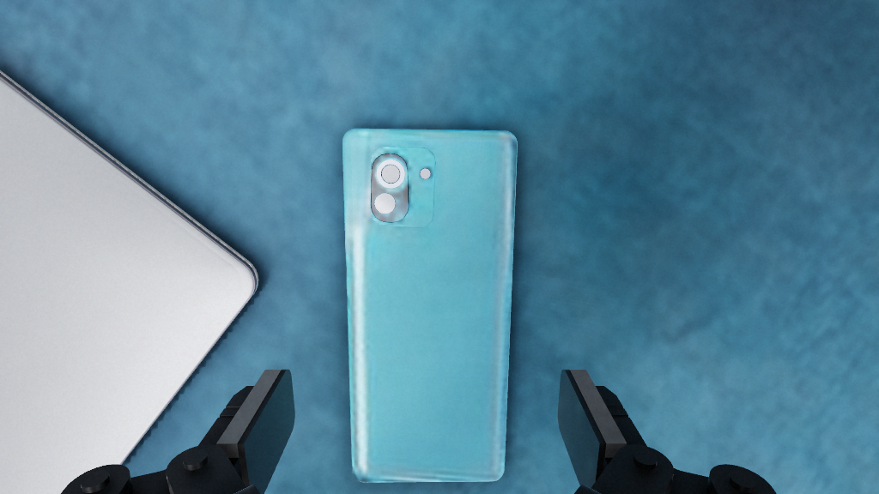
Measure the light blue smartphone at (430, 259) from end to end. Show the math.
Real span ≈ 16.2 cm
Endpoints: (430, 129), (430, 481)
Span in pixels = 481 − 129 = 352 px
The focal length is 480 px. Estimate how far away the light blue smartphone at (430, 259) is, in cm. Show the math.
Distance from the camera = focal length × real span / span in pixels = 480 × 16.2 / 352 = 22.1 cm
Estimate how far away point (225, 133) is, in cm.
21.2
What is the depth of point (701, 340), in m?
0.225
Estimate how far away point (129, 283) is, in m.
0.207
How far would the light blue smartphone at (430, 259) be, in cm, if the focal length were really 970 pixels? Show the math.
Distance from the camera = focal length × real span / span in pixels = 970 × 16.2 / 352 = 44.6 cm
